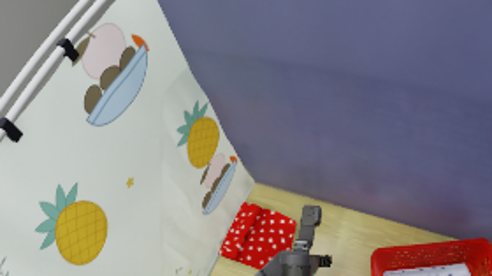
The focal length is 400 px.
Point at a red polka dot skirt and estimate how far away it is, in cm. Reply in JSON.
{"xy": [245, 243], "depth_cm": 121.1}
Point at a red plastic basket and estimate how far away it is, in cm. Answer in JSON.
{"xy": [477, 248], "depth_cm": 96.3}
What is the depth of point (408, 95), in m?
0.69
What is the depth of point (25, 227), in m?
0.58
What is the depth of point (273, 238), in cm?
119.8
